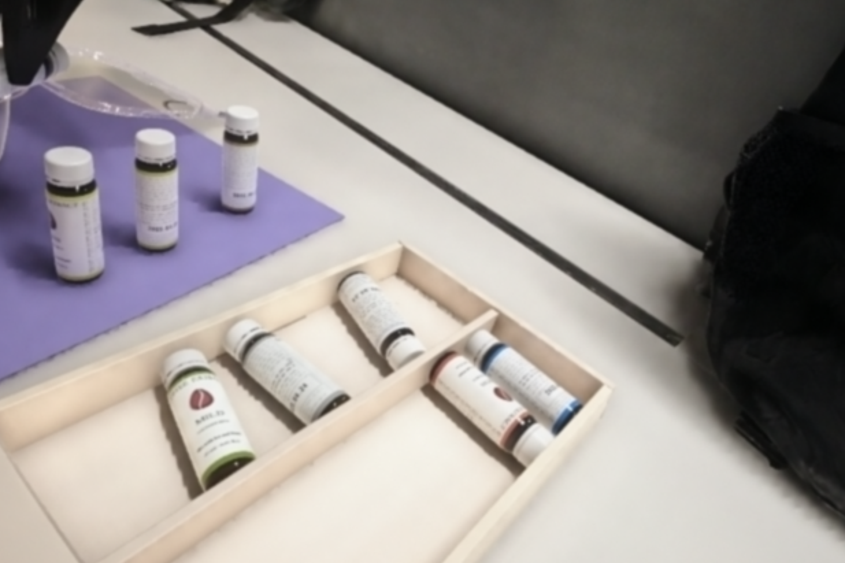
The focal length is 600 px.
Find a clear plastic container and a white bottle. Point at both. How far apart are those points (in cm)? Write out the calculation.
Clear plastic container: at (118, 96), depth ≈ 51.6 cm
White bottle: at (467, 393), depth ≈ 32.3 cm
Difference in the image plane ≈ 36.8 cm
Depth difference = 51.6 − 32.3 = 19.3 cm
Distance = √(difference in the image plane² + depth difference²) = √(36.8² + 19.3²) = 41.6 cm
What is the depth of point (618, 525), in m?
0.30
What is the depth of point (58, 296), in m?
0.34
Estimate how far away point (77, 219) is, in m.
0.33
